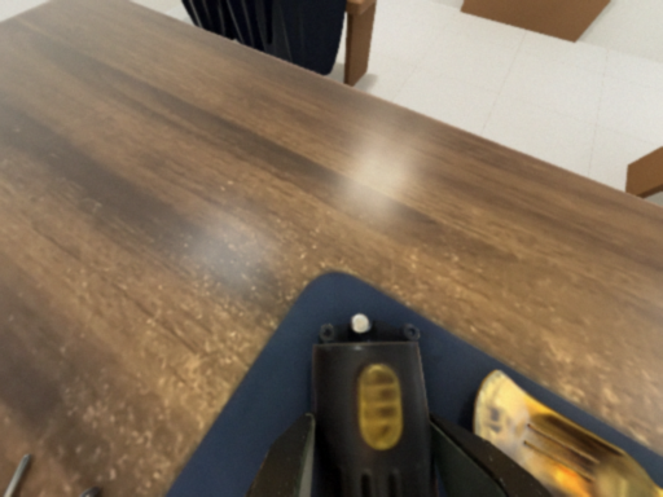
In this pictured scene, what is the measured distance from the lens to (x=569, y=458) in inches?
2.64

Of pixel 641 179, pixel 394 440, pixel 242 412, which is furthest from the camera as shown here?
pixel 641 179

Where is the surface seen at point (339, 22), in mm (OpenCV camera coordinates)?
(37, -982, 877)

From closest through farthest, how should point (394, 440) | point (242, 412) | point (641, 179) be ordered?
point (394, 440) → point (242, 412) → point (641, 179)

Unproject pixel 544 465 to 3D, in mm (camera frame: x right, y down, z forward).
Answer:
(69, 70, 65)

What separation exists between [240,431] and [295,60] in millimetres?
1469

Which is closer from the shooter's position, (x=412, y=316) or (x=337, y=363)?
(x=337, y=363)

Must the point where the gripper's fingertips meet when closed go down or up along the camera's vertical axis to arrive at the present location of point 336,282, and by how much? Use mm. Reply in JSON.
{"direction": "up", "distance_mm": 40}

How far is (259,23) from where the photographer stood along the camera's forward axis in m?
1.039

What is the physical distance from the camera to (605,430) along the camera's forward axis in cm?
7.1

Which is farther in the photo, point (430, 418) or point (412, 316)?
point (412, 316)

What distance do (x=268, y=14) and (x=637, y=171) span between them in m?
2.007

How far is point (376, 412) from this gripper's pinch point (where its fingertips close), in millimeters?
17

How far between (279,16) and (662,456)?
1537mm

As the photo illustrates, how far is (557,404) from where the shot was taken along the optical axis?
0.074 m

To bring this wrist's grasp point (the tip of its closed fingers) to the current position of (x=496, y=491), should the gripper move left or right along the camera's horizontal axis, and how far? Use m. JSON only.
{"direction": "right", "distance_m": 0.018}

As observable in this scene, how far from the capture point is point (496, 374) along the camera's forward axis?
68mm

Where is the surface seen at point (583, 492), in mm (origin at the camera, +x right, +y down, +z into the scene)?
(78, 76, 63)

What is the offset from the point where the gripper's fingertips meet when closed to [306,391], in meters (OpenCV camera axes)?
(-0.021, -0.002, 0.010)

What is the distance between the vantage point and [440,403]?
7.4 cm

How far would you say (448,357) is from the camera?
79 mm

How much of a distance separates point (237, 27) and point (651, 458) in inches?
69.59

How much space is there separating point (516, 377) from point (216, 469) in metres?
0.111

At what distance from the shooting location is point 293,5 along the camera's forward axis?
91.5 cm

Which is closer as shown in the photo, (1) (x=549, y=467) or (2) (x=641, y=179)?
(1) (x=549, y=467)

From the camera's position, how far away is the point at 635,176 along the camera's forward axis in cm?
102.4
